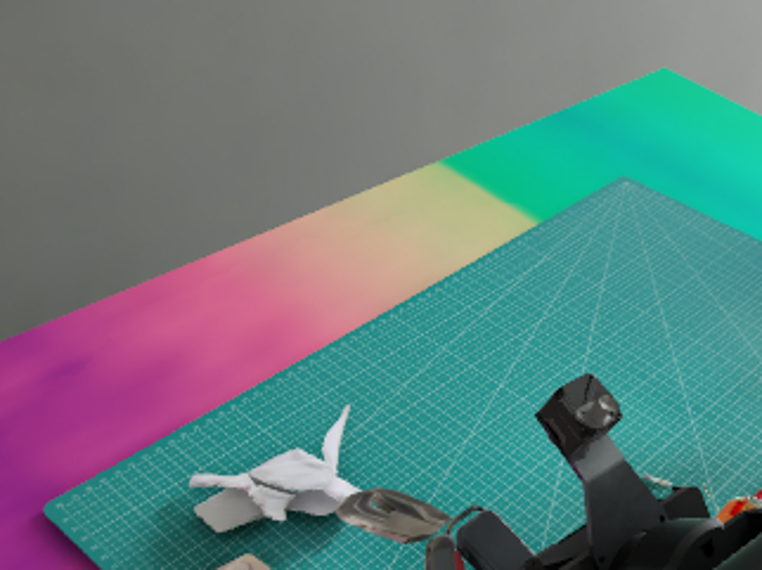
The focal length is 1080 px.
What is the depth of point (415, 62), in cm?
137.1
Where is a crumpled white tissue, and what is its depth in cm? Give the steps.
Location: (315, 493)
Edge pixels: (203, 520), (337, 460)
Span in the image = √((337 − 203)² + (520 − 460)²) = 147 px
True span ≈ 8.8 cm
Distance from the camera = focal length × true span ÷ span in the image = 1080 × 8.8 ÷ 147 = 64.7 cm
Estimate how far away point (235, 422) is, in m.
0.73
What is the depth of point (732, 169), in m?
1.05
